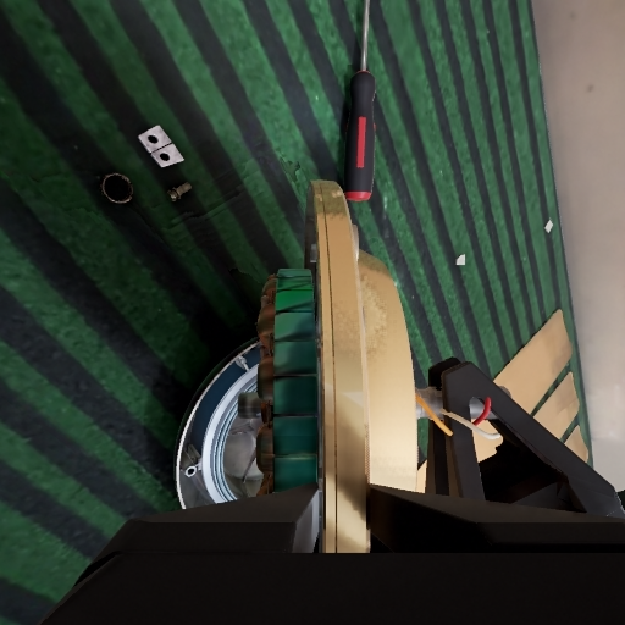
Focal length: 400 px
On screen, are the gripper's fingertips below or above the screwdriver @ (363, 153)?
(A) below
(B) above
A
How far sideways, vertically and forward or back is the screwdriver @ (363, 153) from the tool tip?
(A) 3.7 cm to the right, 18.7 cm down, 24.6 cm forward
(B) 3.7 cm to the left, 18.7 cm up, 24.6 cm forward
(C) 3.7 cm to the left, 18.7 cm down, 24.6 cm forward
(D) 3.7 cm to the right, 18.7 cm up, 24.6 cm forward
D
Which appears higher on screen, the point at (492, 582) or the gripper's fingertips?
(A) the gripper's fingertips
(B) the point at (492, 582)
A
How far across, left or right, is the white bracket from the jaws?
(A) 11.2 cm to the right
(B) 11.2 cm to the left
B
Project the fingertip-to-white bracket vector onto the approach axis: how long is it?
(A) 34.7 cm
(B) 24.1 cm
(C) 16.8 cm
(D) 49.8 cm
C
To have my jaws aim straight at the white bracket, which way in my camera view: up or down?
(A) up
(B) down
A
